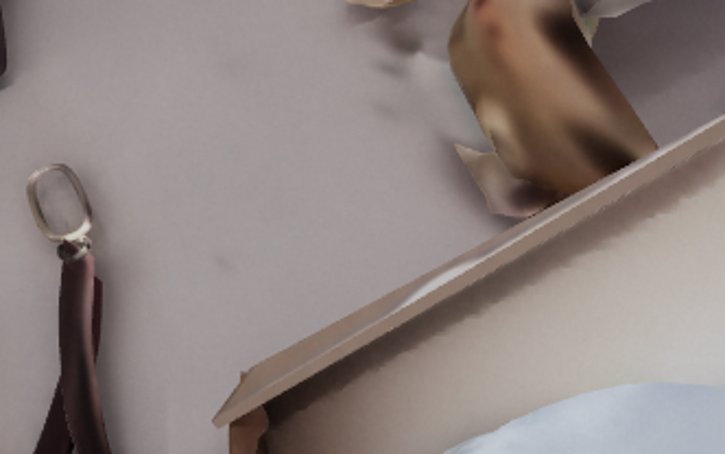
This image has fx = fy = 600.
Query: Checking: how far is the cardboard box at 512,326 from my camera right now, in centimetres? Number only.
Result: 16.9
Query: From the camera, how far is the spot at pixel 503,151, in centimetres? Number only.
Result: 25.2
Query: Tell me the distance from the camera to the spot at pixel 520,169. Give it in centimetres. Number only.
Result: 25.1
Query: What is the distance between the cardboard box at 512,326 and the spot at pixel 84,431, measured point to point, in centimetres? Number only.
Result: 17.5
Query: Give the depth of the spot at pixel 90,380 relative to the camera. Give it in centimetres. Number only.
Result: 23.5
Query: From the camera, how far is the spot at pixel 586,372, in centimetres? Number only.
Result: 15.6
Query: The spot at pixel 84,431 and the spot at pixel 400,409: which of them is farther from the lens?
Result: spot at pixel 84,431
